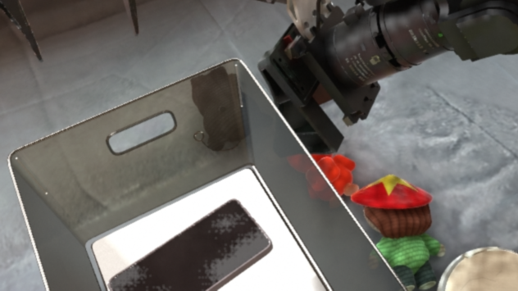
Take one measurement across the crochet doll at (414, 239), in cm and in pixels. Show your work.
Physical span ≈ 10.0 cm
Edges: (381, 178), (436, 279)
Span in the image = √((436 - 381)² + (279 - 178)²) = 115 px
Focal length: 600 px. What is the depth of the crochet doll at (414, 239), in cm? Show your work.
Depth = focal length × physical span / span in the image = 600 × 10.0 / 115 = 52.2 cm
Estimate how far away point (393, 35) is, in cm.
45.4
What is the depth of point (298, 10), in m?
0.476
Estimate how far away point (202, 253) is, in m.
0.547
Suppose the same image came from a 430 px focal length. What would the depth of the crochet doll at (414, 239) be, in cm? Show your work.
Depth = focal length × physical span / span in the image = 430 × 10.0 / 115 = 37.4 cm
